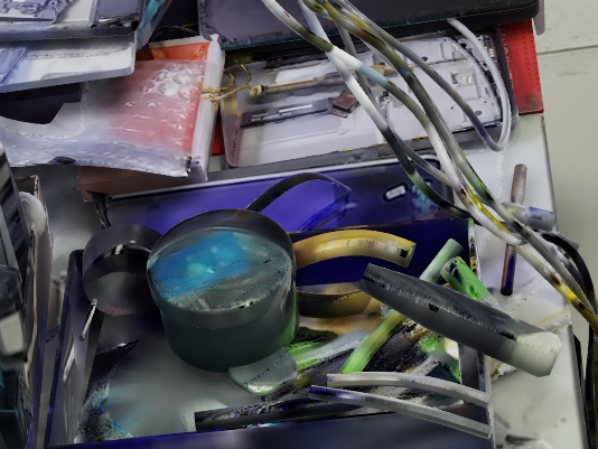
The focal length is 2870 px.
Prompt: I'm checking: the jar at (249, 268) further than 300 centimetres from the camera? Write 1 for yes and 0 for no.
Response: 0

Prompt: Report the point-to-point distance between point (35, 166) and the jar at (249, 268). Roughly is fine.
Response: 20 centimetres

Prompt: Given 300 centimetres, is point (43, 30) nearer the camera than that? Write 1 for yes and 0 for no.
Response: 1

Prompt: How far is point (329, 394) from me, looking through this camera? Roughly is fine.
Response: 118 centimetres

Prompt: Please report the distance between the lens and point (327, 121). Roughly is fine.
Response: 136 centimetres

